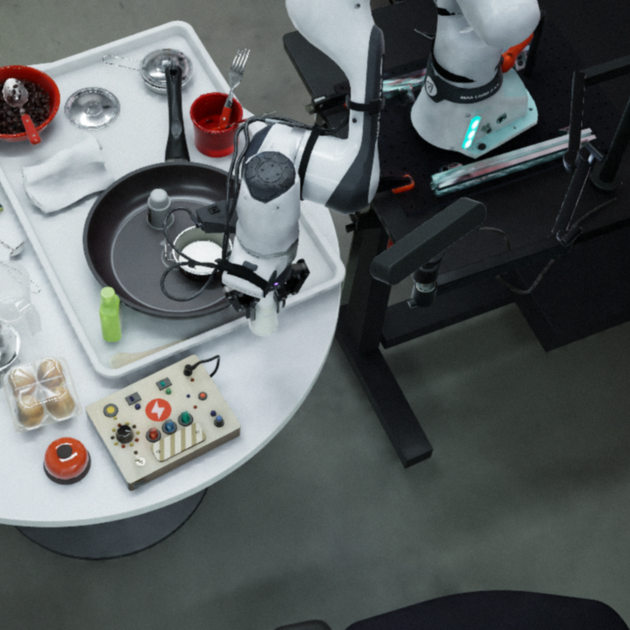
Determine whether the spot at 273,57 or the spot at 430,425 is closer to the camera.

The spot at 430,425

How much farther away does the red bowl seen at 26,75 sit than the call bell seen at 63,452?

0.37 m

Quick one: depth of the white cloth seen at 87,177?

2.22 m

